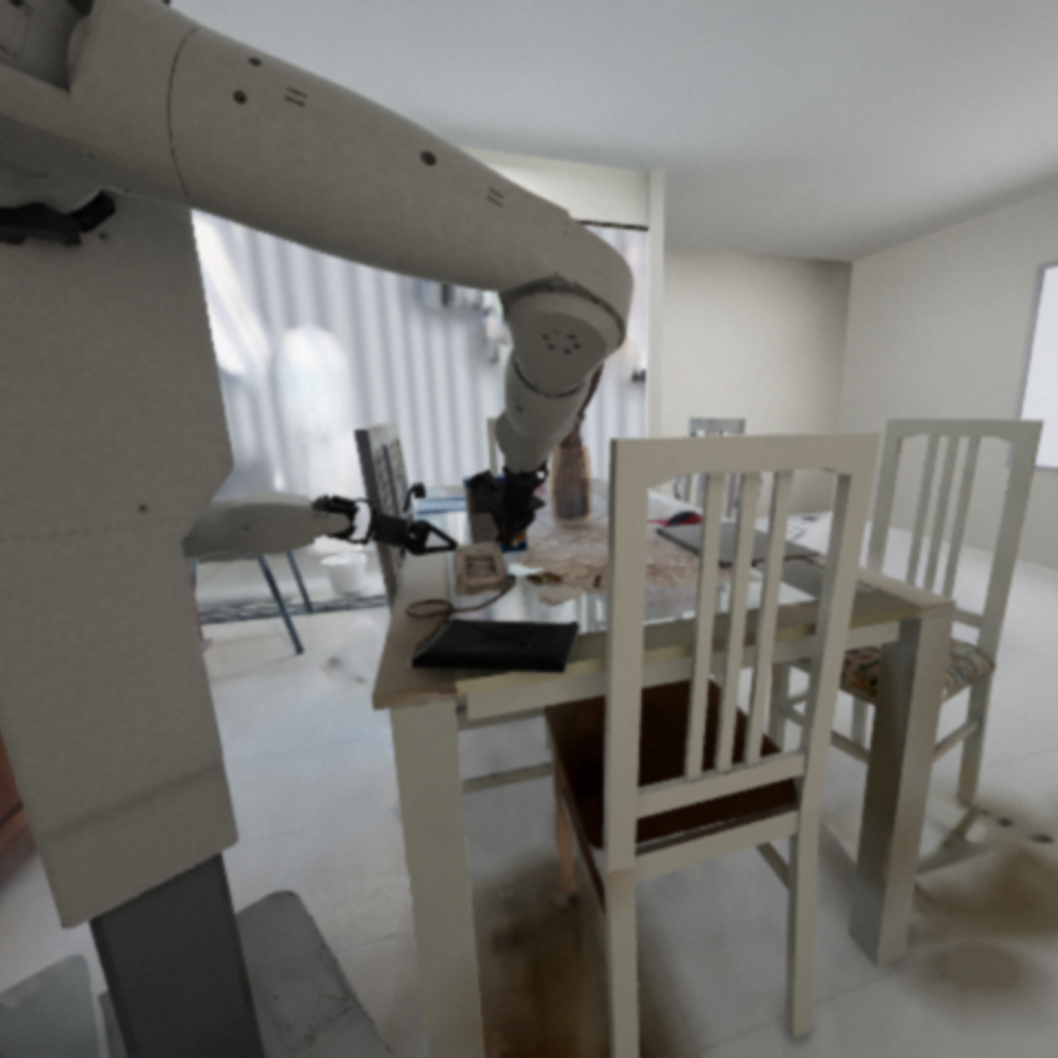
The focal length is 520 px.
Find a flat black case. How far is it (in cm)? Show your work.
Pixel: (521, 653)
Edge pixels: (427, 644), (572, 648)
Size in the image = √((572 - 427)² + (648 - 644)²) = 145 px
Physical size ≈ 20.5 cm
Distance from the camera = focal length × physical size / size in the image = 520 × 20.5 / 145 = 73.5 cm
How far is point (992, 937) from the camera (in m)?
1.16
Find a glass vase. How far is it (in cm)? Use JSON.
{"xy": [563, 474], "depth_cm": 153.5}
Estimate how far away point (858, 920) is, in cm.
113.4
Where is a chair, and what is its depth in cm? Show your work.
Pixel: (653, 739)
Edge pixels: (547, 721), (828, 754)
Size in the image = √((828 - 547)² + (754 - 721)²) = 283 px
Physical size ≈ 54.4 cm
Distance from the camera = focal length × physical size / size in the image = 520 × 54.4 / 283 = 100.0 cm
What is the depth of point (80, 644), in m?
0.51
